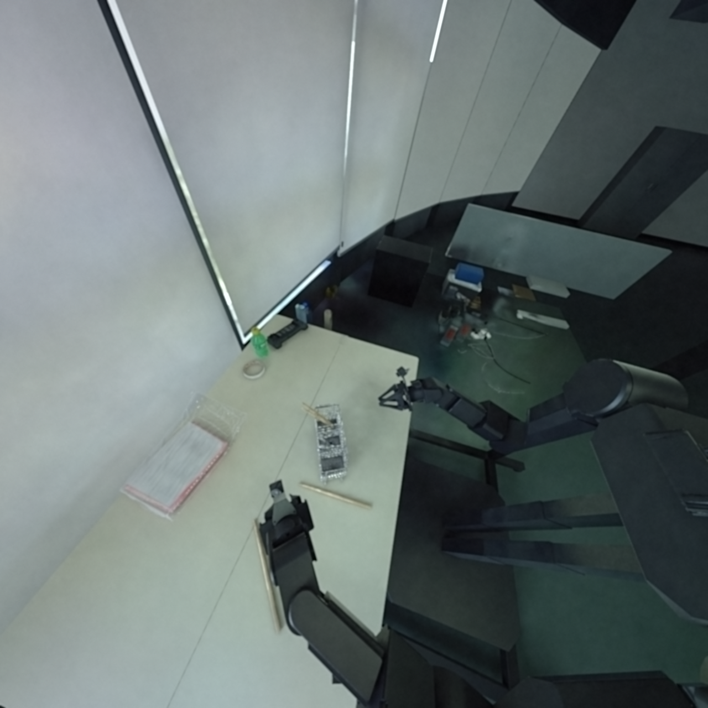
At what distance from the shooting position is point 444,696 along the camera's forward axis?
31.8 cm

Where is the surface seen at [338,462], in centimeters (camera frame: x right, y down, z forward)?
(-5.3, 36.7, 74.6)

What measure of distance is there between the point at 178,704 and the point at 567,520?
3.158ft

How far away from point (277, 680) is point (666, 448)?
837 millimetres

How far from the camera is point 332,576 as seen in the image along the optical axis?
59.0 centimetres

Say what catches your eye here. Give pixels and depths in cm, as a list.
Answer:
- wire basket (328, 464): 73.9 cm
- plastic package (151, 480): 65.2 cm
- black remote controller (274, 339): 103.8 cm

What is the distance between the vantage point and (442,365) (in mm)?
2131

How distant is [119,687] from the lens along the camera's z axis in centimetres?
45.2

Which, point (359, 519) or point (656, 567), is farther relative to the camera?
point (359, 519)

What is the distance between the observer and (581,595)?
1.20m

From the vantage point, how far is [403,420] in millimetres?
896

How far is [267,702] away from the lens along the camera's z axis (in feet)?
1.51

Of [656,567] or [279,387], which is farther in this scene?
[279,387]

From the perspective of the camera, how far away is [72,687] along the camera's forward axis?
1.463 feet

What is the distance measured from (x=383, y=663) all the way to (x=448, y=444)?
4.509 ft

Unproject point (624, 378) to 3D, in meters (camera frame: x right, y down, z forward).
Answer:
(0.498, 0.045, 0.407)

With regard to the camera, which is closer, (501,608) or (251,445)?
(251,445)

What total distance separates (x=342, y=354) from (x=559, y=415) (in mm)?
787
